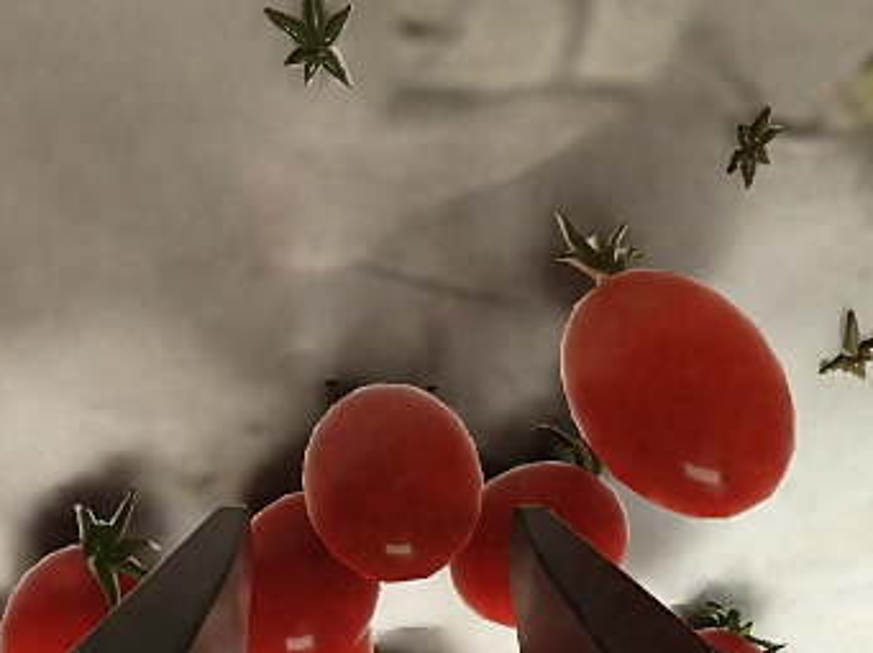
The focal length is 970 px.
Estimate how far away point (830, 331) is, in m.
0.157
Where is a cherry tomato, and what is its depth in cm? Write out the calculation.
Location: (372, 492)
Edges: (392, 384), (392, 583)
Size in the image = 583 - 384 = 199 px
Physical size ~ 2.7 cm
Depth = focal length * physical size / size in the image = 970 * 2.7 / 199 = 13.2 cm
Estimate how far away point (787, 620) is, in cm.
20.1
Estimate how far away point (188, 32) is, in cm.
11.1
